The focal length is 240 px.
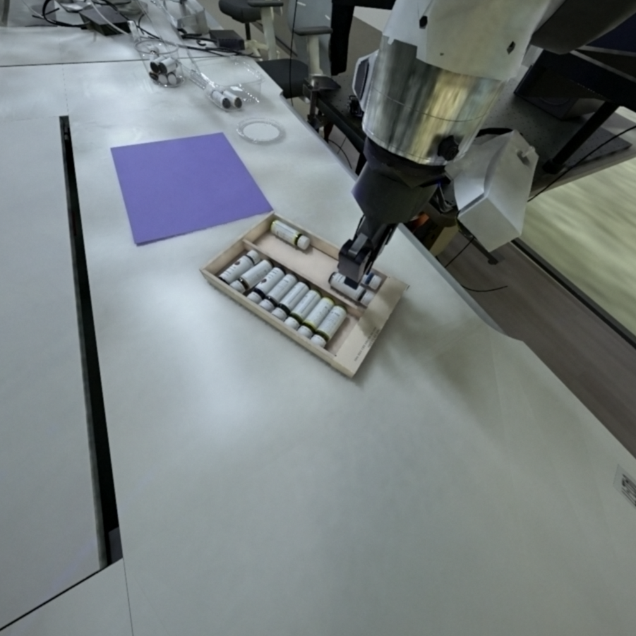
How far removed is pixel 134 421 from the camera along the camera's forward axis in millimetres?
285

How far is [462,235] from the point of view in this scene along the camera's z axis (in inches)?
63.45

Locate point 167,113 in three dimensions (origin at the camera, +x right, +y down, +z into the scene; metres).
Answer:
(-0.405, -0.551, 0.636)

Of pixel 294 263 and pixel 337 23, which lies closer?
pixel 294 263

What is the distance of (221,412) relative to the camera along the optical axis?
0.299 m

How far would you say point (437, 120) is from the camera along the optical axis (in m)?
0.151

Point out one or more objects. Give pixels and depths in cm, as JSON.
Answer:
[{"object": "white bottle", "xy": [310, 323], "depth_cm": 34.1}, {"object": "purple paper", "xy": [155, 177], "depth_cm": 50.3}, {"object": "large clear container", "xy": [230, 84], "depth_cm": 73.9}]

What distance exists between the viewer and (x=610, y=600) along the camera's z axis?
0.815 ft

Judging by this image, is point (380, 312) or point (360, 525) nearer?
point (360, 525)

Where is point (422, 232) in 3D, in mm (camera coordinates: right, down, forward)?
(535, -433, 1205)

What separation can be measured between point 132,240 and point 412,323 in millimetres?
507

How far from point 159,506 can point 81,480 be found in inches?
3.57

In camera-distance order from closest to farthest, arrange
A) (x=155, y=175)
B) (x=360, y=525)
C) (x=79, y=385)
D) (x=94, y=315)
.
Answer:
(x=360, y=525) < (x=79, y=385) < (x=94, y=315) < (x=155, y=175)

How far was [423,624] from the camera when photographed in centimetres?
22.7

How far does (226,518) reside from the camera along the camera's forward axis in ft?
0.822

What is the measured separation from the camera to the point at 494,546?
26.1 centimetres

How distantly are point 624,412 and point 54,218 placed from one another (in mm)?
2131

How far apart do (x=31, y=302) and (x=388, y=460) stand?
21.53 inches
